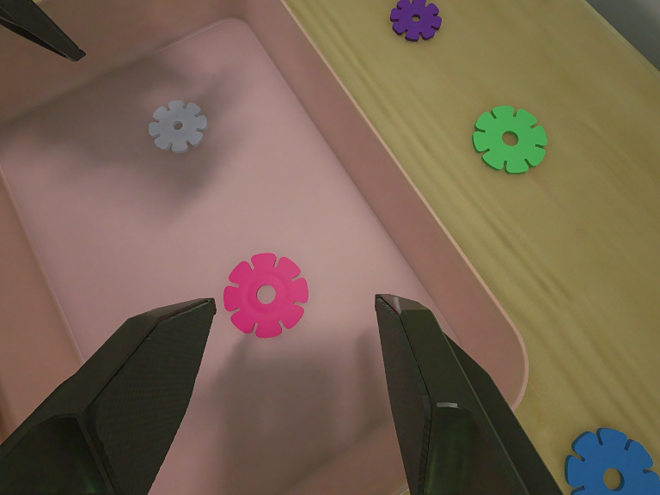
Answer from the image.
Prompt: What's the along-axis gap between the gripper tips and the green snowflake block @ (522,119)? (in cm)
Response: around 10.9 cm

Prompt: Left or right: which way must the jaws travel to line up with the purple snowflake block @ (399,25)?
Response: right

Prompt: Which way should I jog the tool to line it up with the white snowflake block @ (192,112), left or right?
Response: left

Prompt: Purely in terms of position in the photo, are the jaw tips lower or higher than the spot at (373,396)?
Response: higher

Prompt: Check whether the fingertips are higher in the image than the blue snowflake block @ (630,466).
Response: yes

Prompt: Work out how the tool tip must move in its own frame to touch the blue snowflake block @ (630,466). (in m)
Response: right 0.148 m / down 0.092 m / forward 0.009 m

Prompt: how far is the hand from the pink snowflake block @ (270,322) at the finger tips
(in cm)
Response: around 5.8 cm

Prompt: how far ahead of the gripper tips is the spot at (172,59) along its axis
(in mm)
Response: around 128 mm

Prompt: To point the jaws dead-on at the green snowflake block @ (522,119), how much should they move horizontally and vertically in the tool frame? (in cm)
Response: right 12.1 cm / up 5.6 cm

